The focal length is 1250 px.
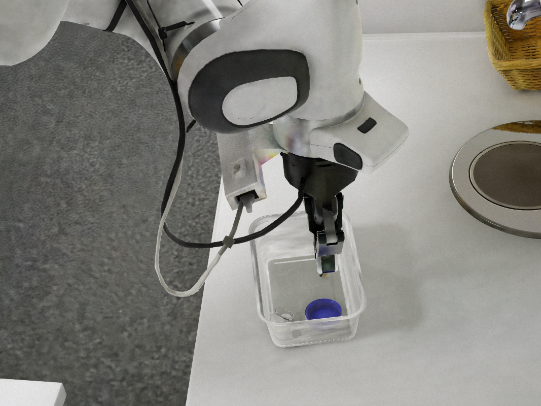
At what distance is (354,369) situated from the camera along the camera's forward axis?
1.30m

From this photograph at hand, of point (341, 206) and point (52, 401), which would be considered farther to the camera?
point (52, 401)

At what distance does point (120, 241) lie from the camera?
282.5cm

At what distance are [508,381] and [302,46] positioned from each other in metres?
0.43

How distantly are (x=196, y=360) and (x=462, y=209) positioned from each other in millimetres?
376

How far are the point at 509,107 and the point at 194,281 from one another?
1.22 metres

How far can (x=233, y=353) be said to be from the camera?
1333 mm

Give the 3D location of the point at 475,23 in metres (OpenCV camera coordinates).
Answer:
(0.285, -0.250, 1.741)

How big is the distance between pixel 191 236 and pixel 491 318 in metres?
1.53

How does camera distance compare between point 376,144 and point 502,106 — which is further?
point 502,106

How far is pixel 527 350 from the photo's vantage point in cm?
130.7

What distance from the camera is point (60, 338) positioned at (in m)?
2.61

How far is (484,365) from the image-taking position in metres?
1.30

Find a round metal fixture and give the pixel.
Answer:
(510, 176)

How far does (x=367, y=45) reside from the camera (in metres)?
1.75

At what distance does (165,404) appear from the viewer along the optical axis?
245.5 cm

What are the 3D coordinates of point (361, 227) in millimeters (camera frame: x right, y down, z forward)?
(107, 29, 1469)

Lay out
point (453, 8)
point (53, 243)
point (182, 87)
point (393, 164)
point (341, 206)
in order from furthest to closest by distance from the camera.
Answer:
1. point (53, 243)
2. point (453, 8)
3. point (393, 164)
4. point (341, 206)
5. point (182, 87)
